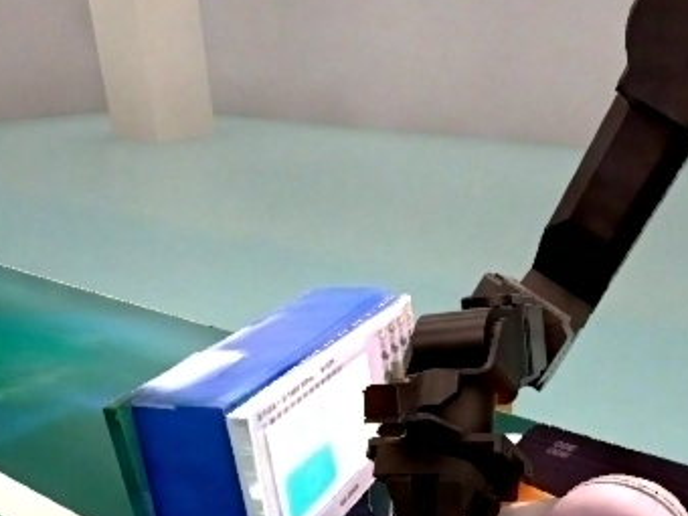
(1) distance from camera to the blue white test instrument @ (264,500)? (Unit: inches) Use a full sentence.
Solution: The blue white test instrument @ (264,500) sits 21.5 in from the camera.
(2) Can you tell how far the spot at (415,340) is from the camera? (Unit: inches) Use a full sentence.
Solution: The z-distance from the camera to the spot at (415,340) is 21.8 in.
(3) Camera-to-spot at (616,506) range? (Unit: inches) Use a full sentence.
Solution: As far as I can tell, the spot at (616,506) is 17.8 in from the camera.
